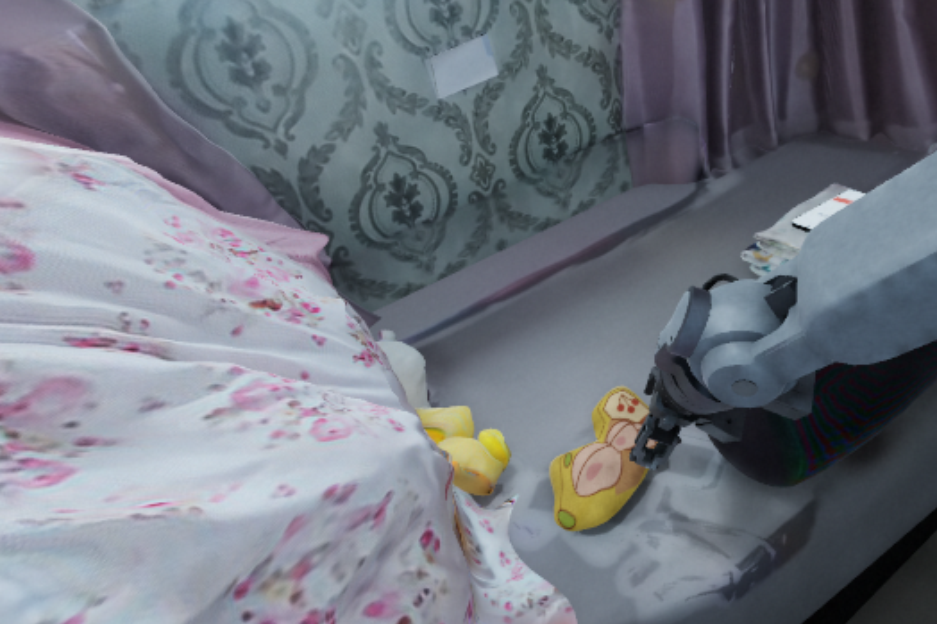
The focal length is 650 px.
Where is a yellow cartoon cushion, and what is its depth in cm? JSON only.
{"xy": [596, 471], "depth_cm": 81.1}
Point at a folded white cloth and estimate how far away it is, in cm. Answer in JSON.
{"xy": [796, 236], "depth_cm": 111.5}
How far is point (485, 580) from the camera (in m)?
0.71
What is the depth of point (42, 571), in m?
0.41
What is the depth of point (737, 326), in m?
0.48
